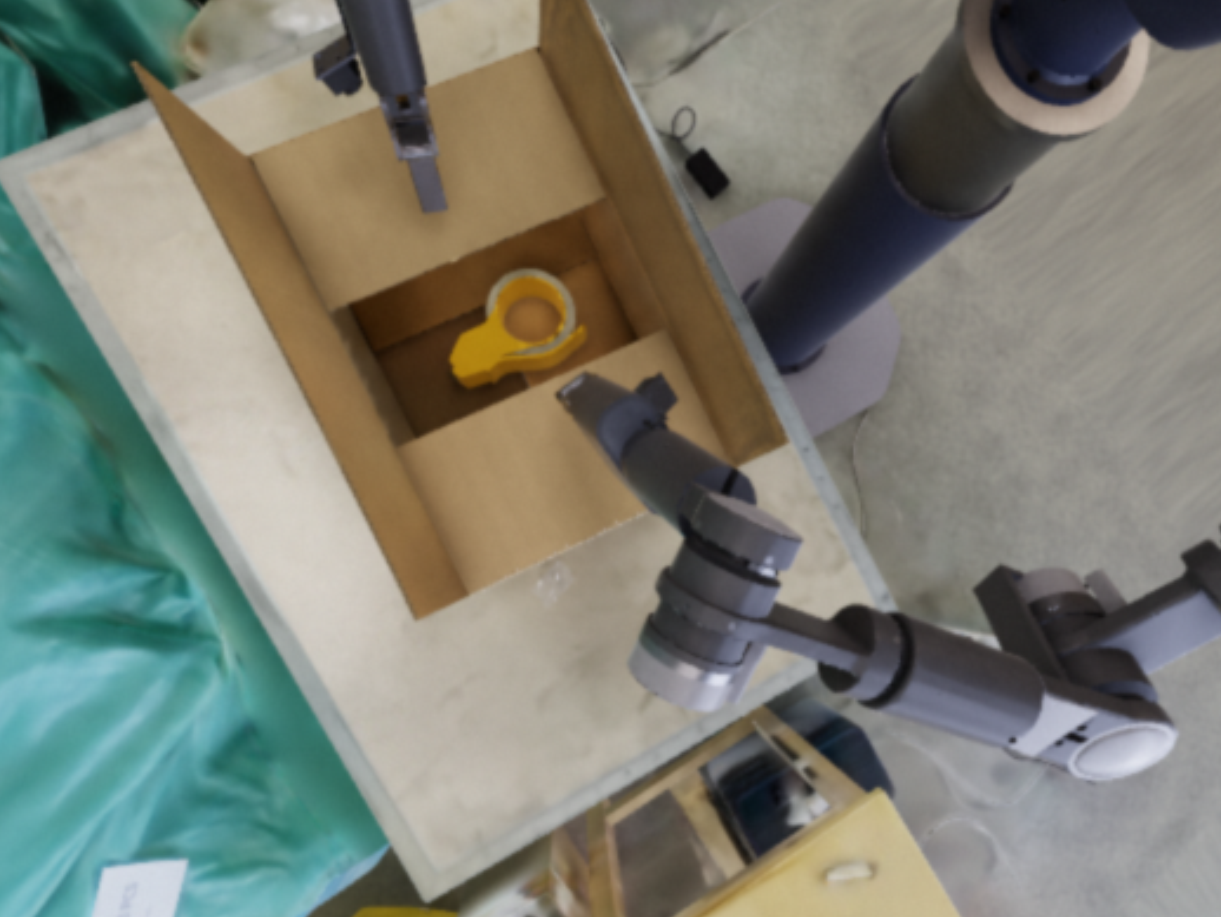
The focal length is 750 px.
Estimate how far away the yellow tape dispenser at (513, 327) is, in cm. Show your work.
True span ≈ 14.9 cm
Edges: (450, 359), (572, 298)
Apparent span = √((572 − 450)² + (359 − 298)²) = 136 px
Depth = focal length × true span ÷ apparent span = 750 × 14.9 ÷ 136 = 82.2 cm
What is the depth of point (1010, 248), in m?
1.75
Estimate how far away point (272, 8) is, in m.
1.10
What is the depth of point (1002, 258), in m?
1.75
